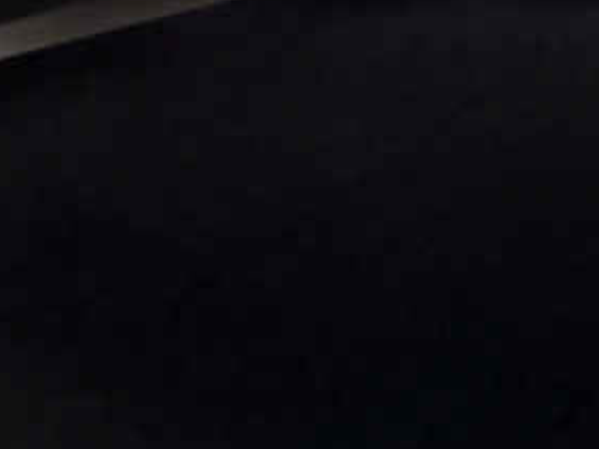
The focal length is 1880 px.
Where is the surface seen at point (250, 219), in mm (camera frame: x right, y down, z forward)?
(-2, 0, 81)

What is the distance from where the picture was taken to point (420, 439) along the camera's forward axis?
0.280 ft

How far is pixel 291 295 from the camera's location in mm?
83

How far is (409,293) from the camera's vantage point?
3.22 inches

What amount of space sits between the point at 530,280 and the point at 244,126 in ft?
0.046

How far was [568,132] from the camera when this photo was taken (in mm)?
77

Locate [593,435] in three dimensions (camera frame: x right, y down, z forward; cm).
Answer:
(1.3, 1.0, 8.4)

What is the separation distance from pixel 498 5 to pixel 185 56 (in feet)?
0.043

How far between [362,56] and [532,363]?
1.6 cm

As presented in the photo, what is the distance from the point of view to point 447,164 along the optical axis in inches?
3.09

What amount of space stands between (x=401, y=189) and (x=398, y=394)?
1.0 cm

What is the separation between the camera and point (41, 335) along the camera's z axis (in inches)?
3.38

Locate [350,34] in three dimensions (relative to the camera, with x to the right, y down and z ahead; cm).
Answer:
(0.2, -0.8, 7.7)

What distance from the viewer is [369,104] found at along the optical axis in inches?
3.07

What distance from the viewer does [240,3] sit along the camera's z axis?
0.077 metres

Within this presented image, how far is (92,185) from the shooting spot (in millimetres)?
82
